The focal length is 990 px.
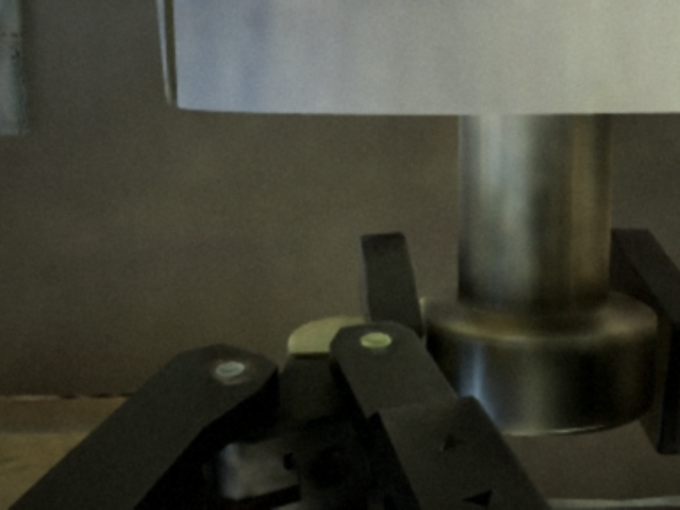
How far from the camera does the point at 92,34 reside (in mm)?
504

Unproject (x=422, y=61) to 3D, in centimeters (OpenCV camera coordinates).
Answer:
(0.8, -1.9, 9.5)

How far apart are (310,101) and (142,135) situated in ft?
1.388

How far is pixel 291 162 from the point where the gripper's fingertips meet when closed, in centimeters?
34.7

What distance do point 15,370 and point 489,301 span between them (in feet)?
1.453

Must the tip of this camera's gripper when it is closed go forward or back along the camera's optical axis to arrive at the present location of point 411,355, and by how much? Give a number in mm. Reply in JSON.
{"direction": "back", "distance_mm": 51}

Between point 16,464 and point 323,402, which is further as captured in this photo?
point 16,464

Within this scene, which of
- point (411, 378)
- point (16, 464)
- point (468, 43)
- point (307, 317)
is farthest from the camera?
point (307, 317)

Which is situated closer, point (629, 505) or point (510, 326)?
point (629, 505)

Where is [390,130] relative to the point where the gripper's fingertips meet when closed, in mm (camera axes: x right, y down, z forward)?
(-2, -68, 336)

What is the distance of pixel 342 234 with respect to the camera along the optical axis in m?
0.518

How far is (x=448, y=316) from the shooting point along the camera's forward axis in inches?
5.52

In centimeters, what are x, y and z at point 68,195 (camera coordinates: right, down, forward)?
(-14.1, -3.1, 51.7)

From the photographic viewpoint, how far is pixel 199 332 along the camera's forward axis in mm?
528

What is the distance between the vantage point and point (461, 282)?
14.4cm

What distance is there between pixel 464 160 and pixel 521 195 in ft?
0.035

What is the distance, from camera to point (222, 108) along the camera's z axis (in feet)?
0.372

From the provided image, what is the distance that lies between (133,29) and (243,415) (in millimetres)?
420

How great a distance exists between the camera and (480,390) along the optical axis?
133 mm

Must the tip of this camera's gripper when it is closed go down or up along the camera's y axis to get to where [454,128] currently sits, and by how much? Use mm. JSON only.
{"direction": "up", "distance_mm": 69}

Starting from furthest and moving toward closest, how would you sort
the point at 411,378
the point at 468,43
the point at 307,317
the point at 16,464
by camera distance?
the point at 307,317 > the point at 16,464 > the point at 411,378 > the point at 468,43

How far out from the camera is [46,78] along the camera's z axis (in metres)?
0.508

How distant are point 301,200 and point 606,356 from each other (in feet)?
1.283

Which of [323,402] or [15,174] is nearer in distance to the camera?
[323,402]

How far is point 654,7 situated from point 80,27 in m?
0.452

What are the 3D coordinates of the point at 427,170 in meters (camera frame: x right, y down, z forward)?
(0.045, -0.044, 0.512)

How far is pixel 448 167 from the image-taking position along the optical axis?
512 millimetres
